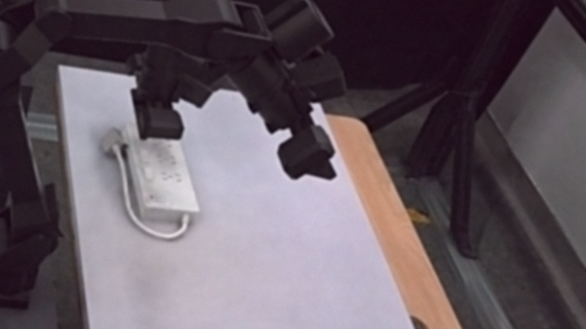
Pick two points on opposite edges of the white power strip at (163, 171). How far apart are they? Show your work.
True size ≈ 9.1 cm
Edges: (132, 179), (186, 167)
Size in pixels = √((186 - 132)² + (179 - 167)²) = 55 px
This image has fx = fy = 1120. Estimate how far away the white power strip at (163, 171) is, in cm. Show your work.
Distance = focal length × true size / size in pixels = 1120 × 9.1 / 55 = 185.3 cm
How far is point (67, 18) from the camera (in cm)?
119.9
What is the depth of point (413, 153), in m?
3.110
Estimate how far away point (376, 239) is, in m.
1.792
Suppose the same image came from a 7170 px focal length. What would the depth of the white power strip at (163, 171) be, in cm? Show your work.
Distance = focal length × true size / size in pixels = 7170 × 9.1 / 55 = 1186.3 cm
